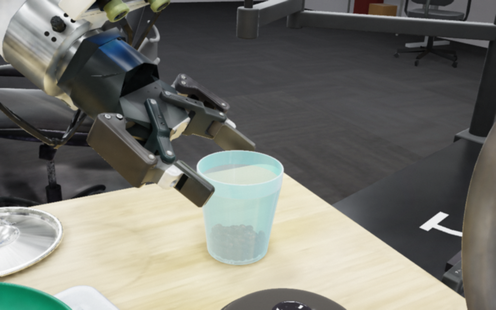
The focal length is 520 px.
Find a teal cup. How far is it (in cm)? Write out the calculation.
Position in the image: (240, 181)
Opposite edges: (240, 150), (240, 264)
Apparent size = 264 - 150 = 114 px
True size: about 10.4 cm
Depth = focal length * true size / apparent size = 520 * 10.4 / 114 = 47.4 cm
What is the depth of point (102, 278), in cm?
42.7
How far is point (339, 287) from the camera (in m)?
0.428
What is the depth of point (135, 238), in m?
0.486
